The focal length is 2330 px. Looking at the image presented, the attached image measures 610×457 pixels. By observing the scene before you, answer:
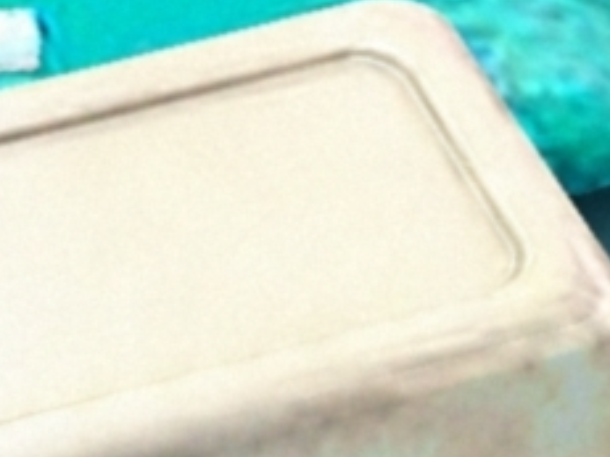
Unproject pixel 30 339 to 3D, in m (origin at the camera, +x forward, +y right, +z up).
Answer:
(0.370, -0.044, -0.018)

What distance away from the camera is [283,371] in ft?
1.201

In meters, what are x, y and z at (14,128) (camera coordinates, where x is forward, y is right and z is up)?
(0.398, -0.050, 0.017)

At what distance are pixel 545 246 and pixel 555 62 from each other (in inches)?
4.09

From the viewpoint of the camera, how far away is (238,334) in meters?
0.373

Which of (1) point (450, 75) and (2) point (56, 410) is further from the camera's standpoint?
(1) point (450, 75)

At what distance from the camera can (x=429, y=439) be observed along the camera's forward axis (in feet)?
1.234

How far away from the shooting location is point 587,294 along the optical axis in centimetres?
38.0

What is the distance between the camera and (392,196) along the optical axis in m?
0.395

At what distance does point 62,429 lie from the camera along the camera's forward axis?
35.6cm

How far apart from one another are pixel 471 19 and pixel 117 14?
0.073 metres

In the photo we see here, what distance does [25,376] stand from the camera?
365mm

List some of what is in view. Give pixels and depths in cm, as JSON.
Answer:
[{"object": "large beige food tray", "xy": [162, 434], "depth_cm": 35.7}]

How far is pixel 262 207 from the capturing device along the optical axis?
1.284ft

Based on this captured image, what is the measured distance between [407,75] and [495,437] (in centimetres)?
7.0

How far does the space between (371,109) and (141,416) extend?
0.079 m

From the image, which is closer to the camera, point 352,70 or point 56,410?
point 56,410
